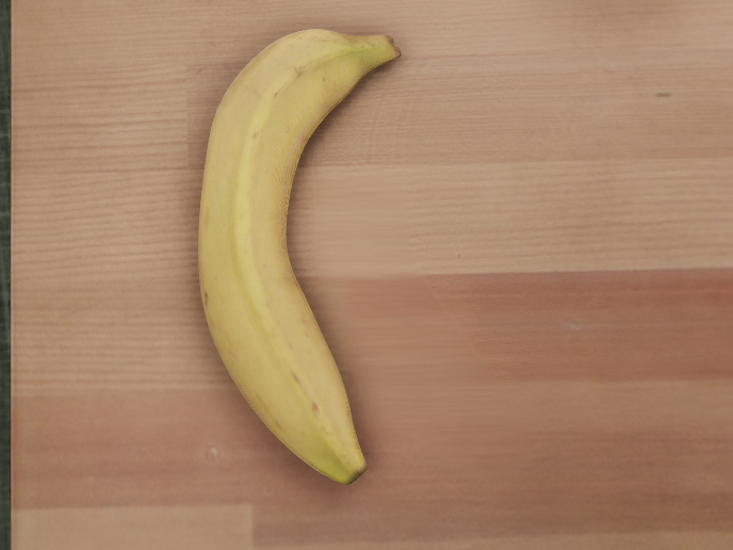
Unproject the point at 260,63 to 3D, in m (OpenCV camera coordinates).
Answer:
(-0.039, -0.079, 0.336)

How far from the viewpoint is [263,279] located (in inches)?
12.90

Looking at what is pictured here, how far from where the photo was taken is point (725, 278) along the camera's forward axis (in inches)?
14.31

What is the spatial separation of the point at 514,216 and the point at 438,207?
0.03 metres

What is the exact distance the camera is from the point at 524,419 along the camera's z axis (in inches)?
14.19

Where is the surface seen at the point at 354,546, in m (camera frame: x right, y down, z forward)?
(-0.005, 0.106, 0.358)

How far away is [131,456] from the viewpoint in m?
0.36

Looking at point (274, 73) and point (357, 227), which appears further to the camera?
point (357, 227)

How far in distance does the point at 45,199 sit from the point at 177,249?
57 mm

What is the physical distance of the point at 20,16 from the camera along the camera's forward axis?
0.37m

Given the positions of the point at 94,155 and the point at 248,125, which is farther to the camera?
the point at 94,155

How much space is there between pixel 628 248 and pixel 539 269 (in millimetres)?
36

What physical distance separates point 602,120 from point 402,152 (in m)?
0.08

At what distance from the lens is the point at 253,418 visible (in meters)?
0.36

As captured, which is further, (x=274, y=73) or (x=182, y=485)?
(x=182, y=485)

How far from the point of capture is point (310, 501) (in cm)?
35.8

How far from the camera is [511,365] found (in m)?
0.36

